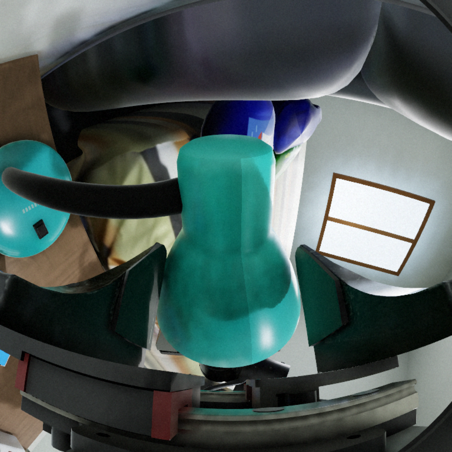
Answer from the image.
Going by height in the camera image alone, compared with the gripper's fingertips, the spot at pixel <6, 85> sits higher.
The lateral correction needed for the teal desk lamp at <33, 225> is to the left.
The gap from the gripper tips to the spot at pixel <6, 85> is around 11.1 inches.
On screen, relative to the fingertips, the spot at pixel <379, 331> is lower.
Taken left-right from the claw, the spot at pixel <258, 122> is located 2.0 inches right.
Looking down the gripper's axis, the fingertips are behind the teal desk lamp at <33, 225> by 1.5 inches.
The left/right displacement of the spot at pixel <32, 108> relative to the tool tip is 8.8 inches left.
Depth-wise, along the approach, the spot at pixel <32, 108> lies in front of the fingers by 5.0 inches.
